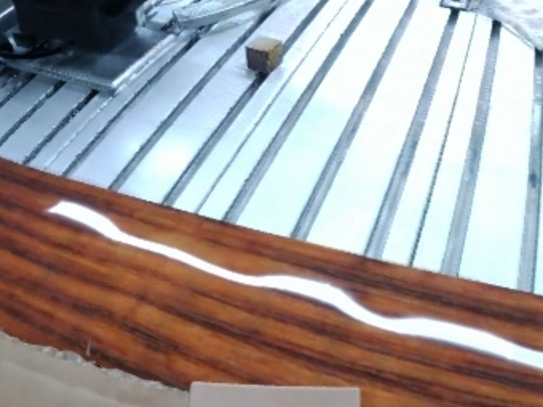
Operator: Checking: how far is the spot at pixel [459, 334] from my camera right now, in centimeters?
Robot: approximately 22.6 centimeters
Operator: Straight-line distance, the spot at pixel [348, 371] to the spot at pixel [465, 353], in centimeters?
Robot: approximately 5.3 centimeters
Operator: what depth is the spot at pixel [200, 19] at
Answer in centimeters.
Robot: approximately 43.8 centimeters
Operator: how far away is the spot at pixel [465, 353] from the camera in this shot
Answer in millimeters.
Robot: approximately 219 millimeters
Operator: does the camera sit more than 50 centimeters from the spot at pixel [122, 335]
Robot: no
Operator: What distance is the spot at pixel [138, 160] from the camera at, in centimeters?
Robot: approximately 34.6 centimeters
